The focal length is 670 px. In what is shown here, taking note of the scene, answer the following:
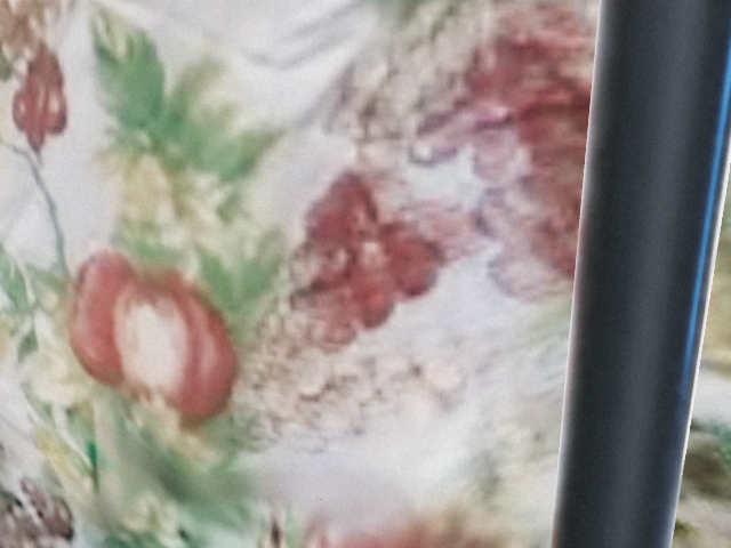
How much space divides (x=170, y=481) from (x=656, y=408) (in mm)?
203

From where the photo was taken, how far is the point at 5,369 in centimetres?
32.4

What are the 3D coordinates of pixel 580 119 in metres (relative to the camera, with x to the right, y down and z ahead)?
(0.063, -0.045, 0.195)

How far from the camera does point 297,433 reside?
238 millimetres

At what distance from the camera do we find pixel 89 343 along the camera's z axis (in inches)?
10.93

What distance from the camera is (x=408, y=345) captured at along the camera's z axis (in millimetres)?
220

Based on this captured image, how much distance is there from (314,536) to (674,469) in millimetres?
161

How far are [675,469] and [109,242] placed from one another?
21.7cm

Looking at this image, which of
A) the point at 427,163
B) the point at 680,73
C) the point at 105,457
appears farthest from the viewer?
the point at 105,457

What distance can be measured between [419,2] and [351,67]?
26 mm

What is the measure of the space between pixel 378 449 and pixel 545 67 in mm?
136

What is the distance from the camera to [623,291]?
0.11m

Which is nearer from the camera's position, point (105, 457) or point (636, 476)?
point (636, 476)

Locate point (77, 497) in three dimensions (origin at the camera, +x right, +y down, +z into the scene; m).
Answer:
(-0.134, 0.104, 0.310)

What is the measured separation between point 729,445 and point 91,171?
0.25 meters

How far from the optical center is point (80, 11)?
0.25 meters

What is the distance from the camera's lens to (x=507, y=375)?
0.745 ft

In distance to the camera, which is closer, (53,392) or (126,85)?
(126,85)

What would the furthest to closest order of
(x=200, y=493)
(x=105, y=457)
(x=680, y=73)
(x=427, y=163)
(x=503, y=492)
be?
(x=105, y=457), (x=200, y=493), (x=503, y=492), (x=427, y=163), (x=680, y=73)

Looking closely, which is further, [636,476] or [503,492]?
[503,492]

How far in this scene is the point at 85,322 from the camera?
0.28 m

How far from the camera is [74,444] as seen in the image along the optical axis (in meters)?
0.30

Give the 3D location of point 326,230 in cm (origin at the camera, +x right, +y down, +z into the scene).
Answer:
(-1.2, -1.4, 20.7)
